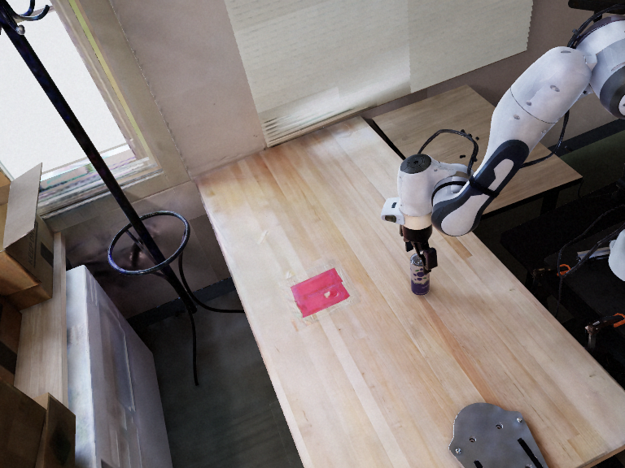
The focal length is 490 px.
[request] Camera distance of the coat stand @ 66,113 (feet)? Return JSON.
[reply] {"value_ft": 4.7}
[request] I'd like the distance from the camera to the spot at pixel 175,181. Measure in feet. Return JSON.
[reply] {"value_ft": 6.5}
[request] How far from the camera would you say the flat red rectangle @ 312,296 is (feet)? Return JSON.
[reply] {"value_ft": 4.9}
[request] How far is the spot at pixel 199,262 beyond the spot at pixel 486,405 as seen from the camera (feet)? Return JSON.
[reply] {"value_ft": 3.9}
